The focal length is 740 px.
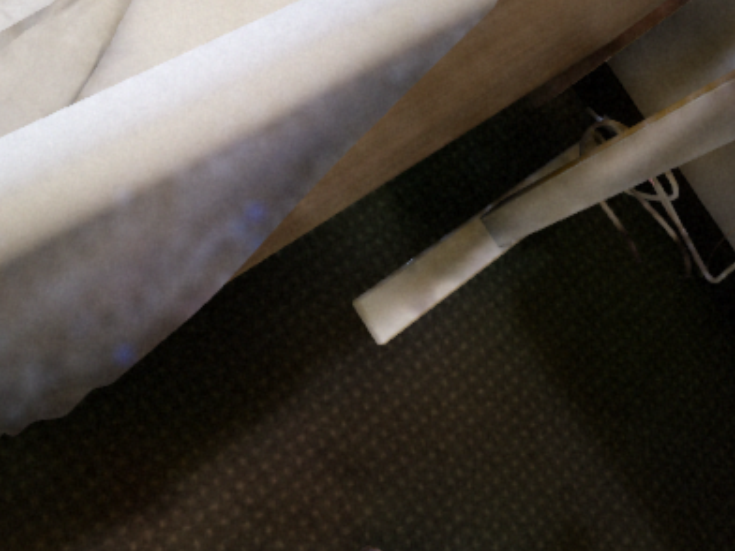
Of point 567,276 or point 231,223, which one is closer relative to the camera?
point 231,223

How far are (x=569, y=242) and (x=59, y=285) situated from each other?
1379 mm

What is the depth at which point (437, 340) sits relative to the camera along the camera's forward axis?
4.478 ft

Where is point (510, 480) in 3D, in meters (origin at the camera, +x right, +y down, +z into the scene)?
(0.257, 0.370, 1.360)

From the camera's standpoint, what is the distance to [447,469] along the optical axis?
4.313ft

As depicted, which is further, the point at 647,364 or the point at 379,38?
the point at 647,364

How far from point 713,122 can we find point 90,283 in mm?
891

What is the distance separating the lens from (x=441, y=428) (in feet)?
4.358

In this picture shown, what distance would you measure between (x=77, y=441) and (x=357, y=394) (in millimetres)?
462

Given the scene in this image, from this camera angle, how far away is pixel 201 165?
0.233 meters

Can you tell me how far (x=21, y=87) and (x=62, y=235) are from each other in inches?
13.75

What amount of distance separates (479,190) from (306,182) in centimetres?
113.4

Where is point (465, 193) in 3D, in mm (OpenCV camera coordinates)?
(192, -160, 1462)

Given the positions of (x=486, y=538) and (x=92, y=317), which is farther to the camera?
(x=486, y=538)

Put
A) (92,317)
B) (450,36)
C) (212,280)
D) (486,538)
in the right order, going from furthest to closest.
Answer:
1. (486,538)
2. (212,280)
3. (92,317)
4. (450,36)

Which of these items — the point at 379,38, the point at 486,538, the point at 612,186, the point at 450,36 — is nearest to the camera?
the point at 379,38

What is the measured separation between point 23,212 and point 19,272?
2.9 cm

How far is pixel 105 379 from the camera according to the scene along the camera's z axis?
2.362 ft

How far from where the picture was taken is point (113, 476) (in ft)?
3.589

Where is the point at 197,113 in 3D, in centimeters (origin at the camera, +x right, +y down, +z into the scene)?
(-5.1, -4.8, 21.7)

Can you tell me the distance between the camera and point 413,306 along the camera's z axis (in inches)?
51.87

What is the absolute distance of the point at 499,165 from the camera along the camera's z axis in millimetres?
1510

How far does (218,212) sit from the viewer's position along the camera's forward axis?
313 millimetres
